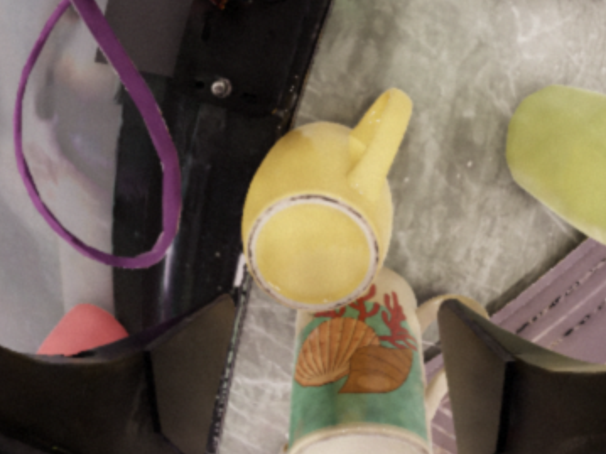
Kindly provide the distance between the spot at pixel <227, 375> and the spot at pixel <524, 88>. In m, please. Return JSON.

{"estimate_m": 0.340}

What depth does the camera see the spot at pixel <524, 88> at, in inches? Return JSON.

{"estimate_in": 8.2}

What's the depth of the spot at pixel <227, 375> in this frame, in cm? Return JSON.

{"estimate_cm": 33.6}

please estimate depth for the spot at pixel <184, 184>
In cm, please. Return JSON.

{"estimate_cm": 26.4}

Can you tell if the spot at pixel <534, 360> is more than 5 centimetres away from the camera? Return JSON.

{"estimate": true}

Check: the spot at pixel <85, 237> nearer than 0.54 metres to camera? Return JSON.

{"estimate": true}

